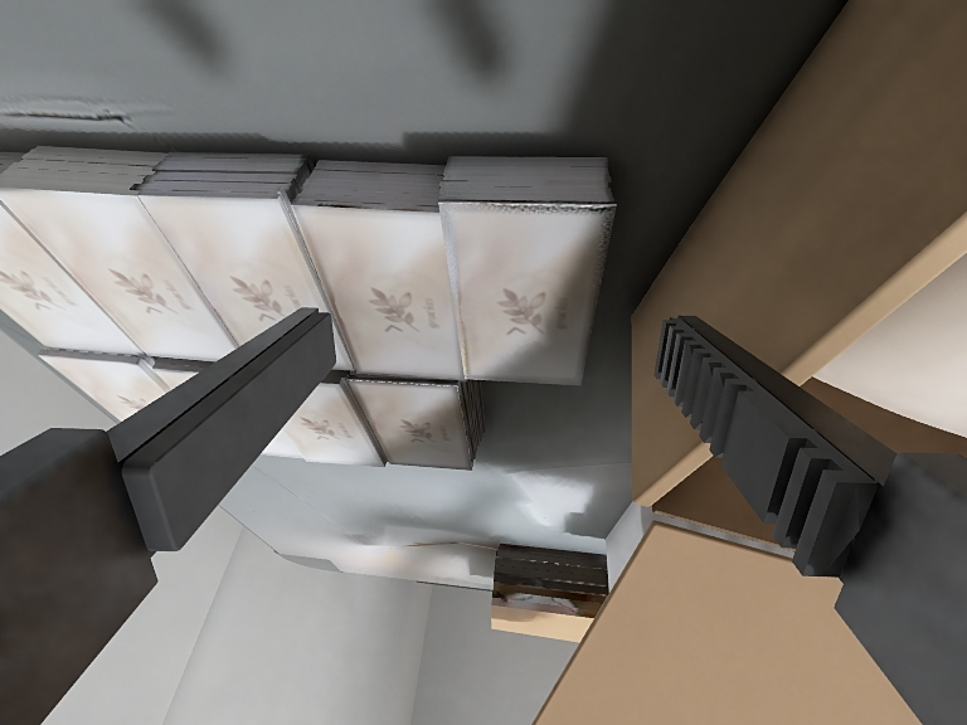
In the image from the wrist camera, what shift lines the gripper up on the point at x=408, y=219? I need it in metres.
The offset is 0.028 m left and 0.019 m up.
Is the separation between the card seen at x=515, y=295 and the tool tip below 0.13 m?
yes
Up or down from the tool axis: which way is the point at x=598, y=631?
To aim directly at the point at x=598, y=631, the end effector must shift, in its own frame, down.
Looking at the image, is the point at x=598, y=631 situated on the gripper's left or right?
Right, as far as I can tell.
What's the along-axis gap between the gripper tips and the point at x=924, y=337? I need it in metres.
About 0.025 m.
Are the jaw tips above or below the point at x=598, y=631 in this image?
In the image, the jaw tips are above the point at x=598, y=631.
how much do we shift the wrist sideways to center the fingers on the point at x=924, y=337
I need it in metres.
Should be 0.110 m right.
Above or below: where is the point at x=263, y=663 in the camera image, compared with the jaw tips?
The point at x=263, y=663 appears below the jaw tips in the camera image.
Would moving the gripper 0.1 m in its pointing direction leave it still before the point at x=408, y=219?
no
